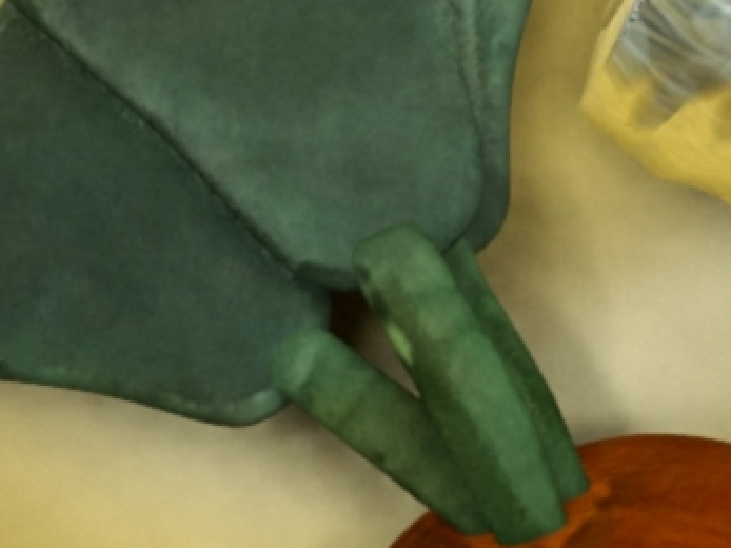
Between pixel (624, 315) and pixel (190, 302), the one that comes first in depth is pixel (190, 302).
The direct distance between pixel (624, 315) and pixel (218, 15) works out to 0.08m.
The z-distance from the camera to the plush vegetable toy @ (312, 72) is 0.14m.
The camera is separated from pixel (649, 527) by 0.12m.
Between pixel (639, 376) and pixel (466, 481), the lens is nearest to pixel (466, 481).
The range from the camera to pixel (559, 390) is 0.17m.
